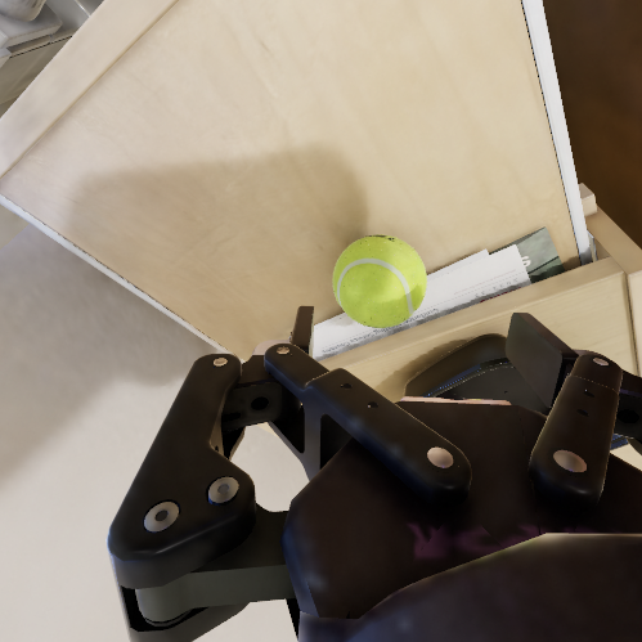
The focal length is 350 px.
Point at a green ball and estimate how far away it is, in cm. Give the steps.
Pixel: (373, 279)
Opposite edges: (337, 302), (421, 260)
Apparent size = √((421 - 337)² + (302 - 260)²) = 94 px
Physical size ≈ 6.4 cm
Depth = focal length × physical size / apparent size = 350 × 6.4 / 94 = 23.8 cm
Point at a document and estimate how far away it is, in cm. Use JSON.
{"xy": [546, 263], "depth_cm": 28.2}
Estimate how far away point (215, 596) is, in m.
0.061
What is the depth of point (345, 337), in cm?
34.3
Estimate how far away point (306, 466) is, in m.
0.099
